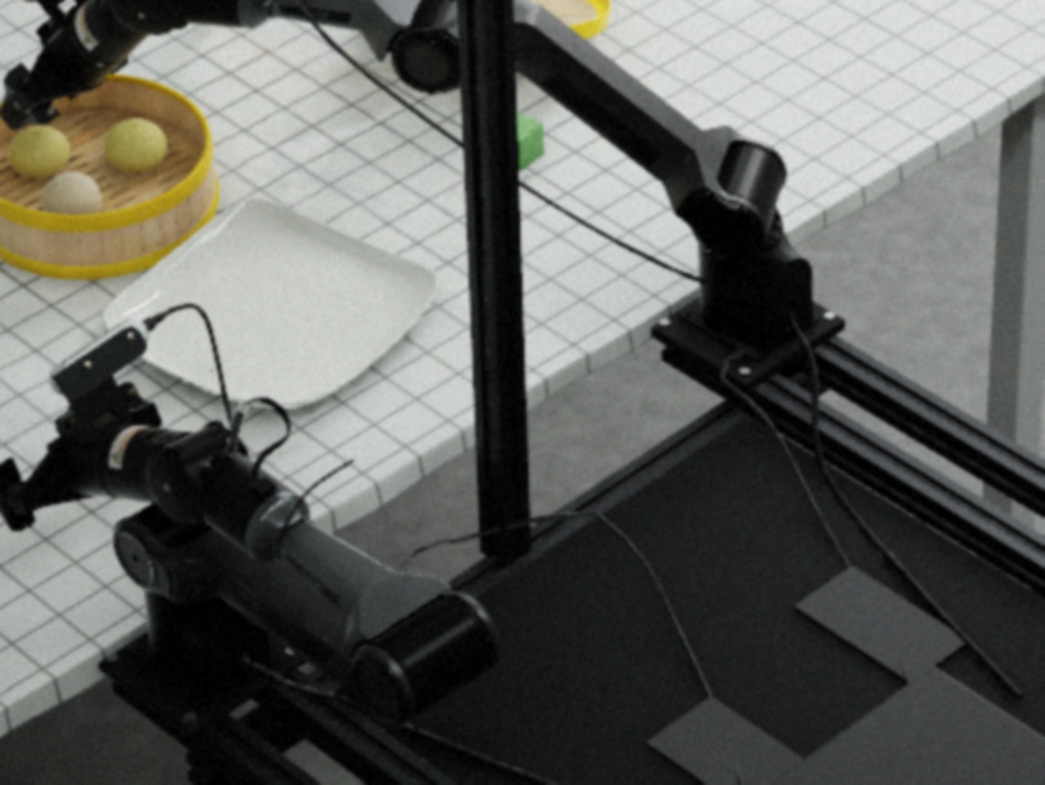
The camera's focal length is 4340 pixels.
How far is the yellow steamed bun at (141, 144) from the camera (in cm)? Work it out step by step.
Actual span ≈ 5.7 cm
Edge pixels: (103, 144), (167, 144)
Span in pixels = 167 - 103 = 64 px
Depth = focal length · actual span / span in pixels = 4340 · 5.7 / 64 = 386.5 cm
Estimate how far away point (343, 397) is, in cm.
363.4
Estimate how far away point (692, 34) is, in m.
4.027
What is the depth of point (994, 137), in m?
5.139
